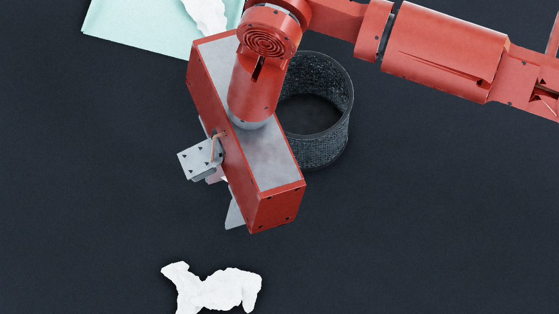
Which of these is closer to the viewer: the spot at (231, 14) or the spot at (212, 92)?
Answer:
the spot at (212, 92)
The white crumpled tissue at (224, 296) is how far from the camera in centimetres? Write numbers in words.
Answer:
one hundred seventy-nine centimetres
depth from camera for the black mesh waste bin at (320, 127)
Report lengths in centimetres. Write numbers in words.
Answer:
one hundred eighty-six centimetres
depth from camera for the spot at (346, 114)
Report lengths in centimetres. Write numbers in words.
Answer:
one hundred seventy-seven centimetres
